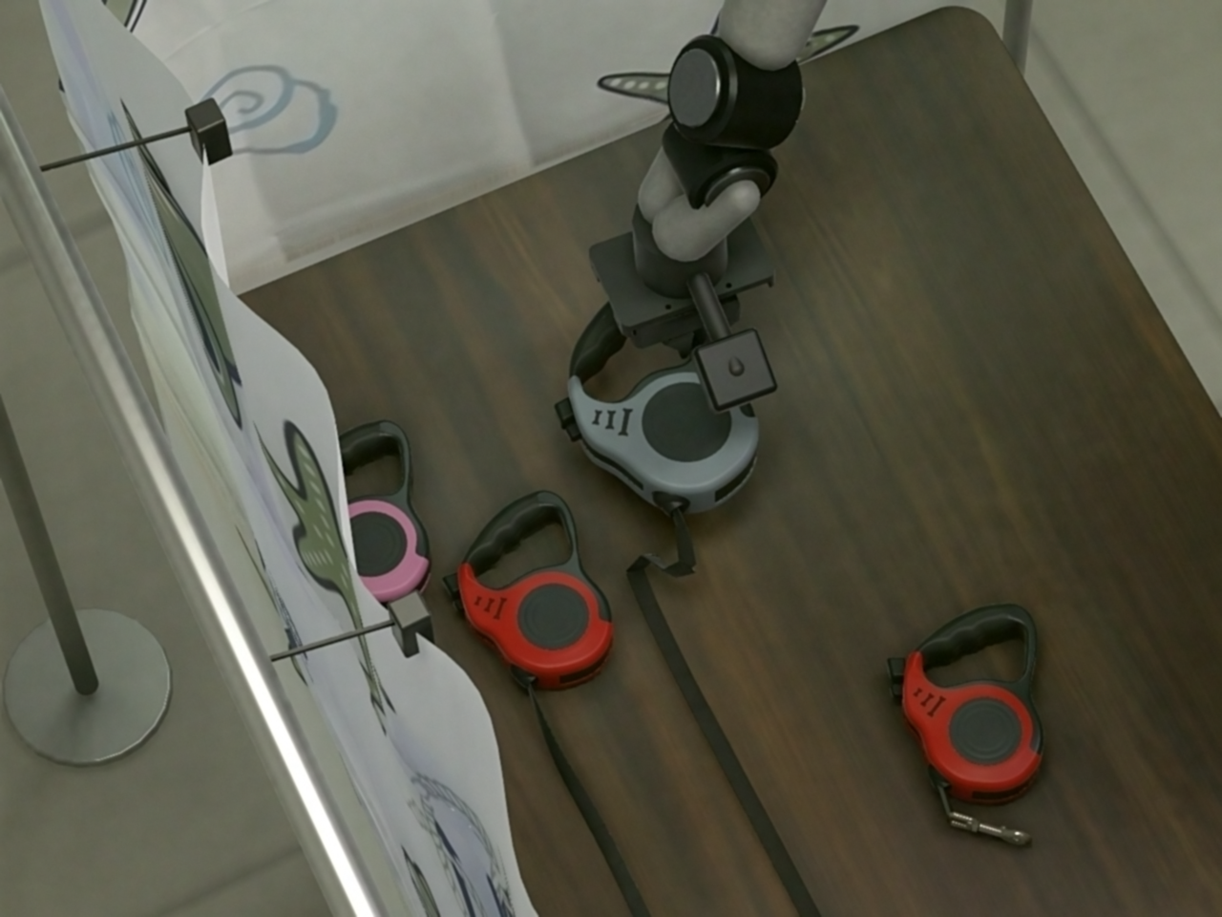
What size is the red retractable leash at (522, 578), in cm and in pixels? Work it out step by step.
Real span ≈ 12.1 cm
Edges: (492, 517), (575, 683)
Span in the image = √((575 − 492)² + (683 − 517)²) = 186 px
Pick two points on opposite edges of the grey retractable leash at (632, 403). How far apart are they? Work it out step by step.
Real span ≈ 13.6 cm
Edges: (570, 358), (744, 484)
Span in the image = √((744 − 570)² + (484 − 358)²) = 215 px
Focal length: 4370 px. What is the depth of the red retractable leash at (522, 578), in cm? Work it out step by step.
Distance from the camera = focal length × real span ÷ span in the image = 4370 × 12.1 ÷ 186 = 284.3 cm
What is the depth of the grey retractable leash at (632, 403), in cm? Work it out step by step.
Distance from the camera = focal length × real span ÷ span in the image = 4370 × 13.6 ÷ 215 = 276.4 cm
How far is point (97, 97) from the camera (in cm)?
229.8
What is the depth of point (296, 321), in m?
2.884
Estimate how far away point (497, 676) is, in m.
2.769
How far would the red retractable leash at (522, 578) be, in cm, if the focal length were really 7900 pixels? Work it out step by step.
Distance from the camera = focal length × real span ÷ span in the image = 7900 × 12.1 ÷ 186 = 513.9 cm
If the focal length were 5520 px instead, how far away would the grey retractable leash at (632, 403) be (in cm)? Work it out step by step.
Distance from the camera = focal length × real span ÷ span in the image = 5520 × 13.6 ÷ 215 = 349.2 cm
